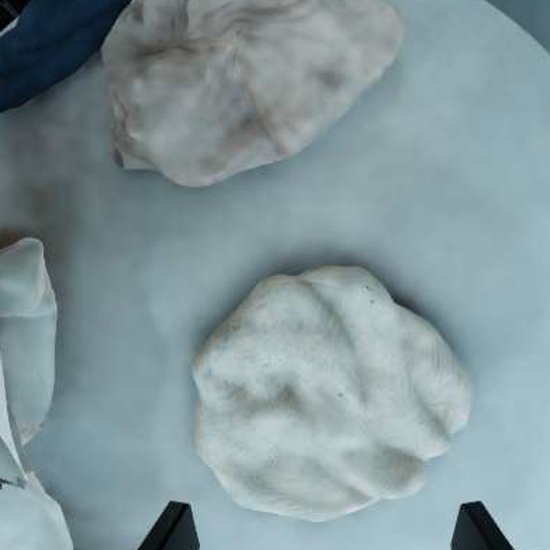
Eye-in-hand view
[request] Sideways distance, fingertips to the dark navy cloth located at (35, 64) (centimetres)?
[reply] That's 23.1 cm to the left.
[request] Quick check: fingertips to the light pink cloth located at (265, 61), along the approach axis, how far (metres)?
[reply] Estimated 0.053 m.
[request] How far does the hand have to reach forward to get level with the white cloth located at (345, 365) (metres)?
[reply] The white cloth located at (345, 365): 0.075 m.
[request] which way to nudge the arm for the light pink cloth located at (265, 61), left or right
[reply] Left.
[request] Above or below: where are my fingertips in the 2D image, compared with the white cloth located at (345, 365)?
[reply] In the 2D image, the fingertips are below the white cloth located at (345, 365).
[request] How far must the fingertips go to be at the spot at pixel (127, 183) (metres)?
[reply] That's about 0.218 m.
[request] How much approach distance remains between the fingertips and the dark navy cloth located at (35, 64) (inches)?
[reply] The dark navy cloth located at (35, 64): 2.8 in.
